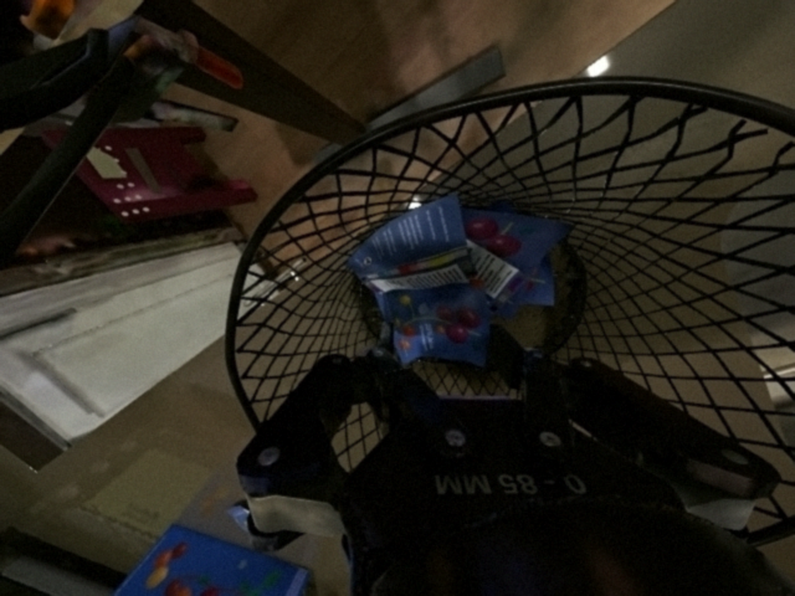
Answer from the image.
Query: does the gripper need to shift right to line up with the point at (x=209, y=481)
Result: no
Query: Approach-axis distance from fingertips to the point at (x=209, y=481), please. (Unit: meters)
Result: Measured along the approach axis, the fingertips are short of the point at (x=209, y=481) by 0.109 meters.
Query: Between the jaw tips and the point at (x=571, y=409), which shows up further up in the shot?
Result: The jaw tips are further up in the shot.
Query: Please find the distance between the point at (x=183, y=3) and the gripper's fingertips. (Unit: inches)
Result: Right now, the point at (x=183, y=3) is 17.2 inches from the gripper tips.
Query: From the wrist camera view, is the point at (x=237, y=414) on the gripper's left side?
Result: yes
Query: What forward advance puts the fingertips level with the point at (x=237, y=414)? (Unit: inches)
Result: The along-axis distance from the fingertips to the point at (x=237, y=414) works out to 3.2 inches.
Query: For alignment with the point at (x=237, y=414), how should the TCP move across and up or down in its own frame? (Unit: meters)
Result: To center the point at (x=237, y=414) on the tool axis, the gripper moves 0.205 meters to the left and 0.138 meters down.
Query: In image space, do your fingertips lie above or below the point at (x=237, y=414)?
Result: The fingertips appear above the point at (x=237, y=414) in the frame.
